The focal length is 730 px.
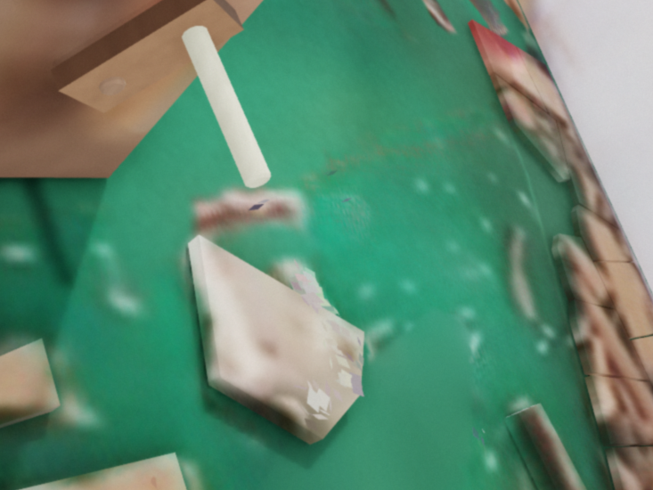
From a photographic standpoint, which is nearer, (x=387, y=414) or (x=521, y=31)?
(x=387, y=414)

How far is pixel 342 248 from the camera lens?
18.8cm

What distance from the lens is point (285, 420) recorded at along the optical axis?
0.472ft

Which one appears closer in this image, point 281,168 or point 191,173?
point 191,173

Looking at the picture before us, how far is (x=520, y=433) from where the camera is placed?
0.20 meters

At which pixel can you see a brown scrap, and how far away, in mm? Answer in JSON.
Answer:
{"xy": [608, 334], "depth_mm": 269}

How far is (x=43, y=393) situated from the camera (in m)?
0.11

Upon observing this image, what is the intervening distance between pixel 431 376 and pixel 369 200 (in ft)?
0.17

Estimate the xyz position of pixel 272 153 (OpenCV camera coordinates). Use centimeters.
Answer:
(-1.4, -2.3, 18.6)

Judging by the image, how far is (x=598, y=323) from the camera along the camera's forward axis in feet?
0.88

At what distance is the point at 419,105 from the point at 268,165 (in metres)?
0.09

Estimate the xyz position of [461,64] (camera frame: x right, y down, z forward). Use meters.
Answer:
(0.056, -0.074, 0.300)

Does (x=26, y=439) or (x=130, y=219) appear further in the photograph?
(x=130, y=219)

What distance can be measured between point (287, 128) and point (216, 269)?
0.199 ft

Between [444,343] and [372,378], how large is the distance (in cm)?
3.5

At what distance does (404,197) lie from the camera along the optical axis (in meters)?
0.22

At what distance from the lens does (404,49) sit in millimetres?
269

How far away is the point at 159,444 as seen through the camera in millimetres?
126
